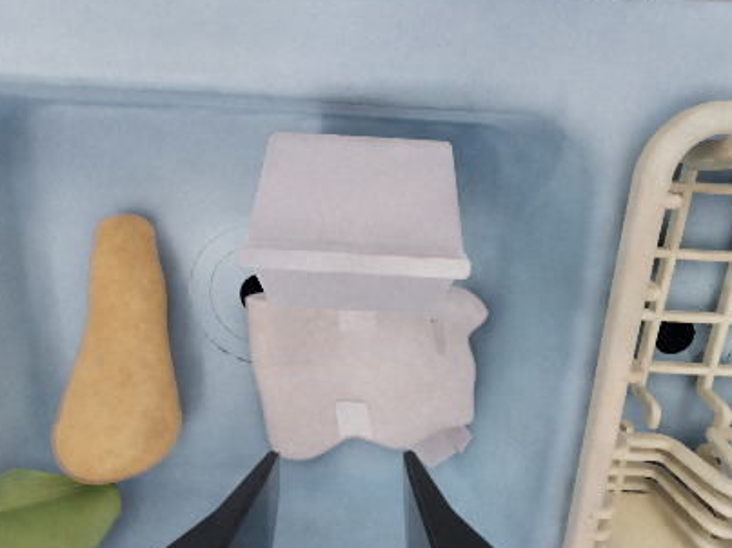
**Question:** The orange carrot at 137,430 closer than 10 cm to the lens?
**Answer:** Nope

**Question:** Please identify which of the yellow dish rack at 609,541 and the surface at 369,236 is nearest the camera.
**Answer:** surface at 369,236

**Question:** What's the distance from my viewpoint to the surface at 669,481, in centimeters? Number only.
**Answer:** 18.3

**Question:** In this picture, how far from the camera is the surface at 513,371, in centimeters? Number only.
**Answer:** 17.9

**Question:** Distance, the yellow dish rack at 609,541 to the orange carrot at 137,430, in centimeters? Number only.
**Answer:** 18.1

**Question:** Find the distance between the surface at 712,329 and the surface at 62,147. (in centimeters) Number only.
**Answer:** 26.9

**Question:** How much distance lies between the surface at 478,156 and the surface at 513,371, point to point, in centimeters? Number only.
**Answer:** 8.4

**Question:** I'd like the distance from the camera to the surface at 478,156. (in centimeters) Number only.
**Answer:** 17.2

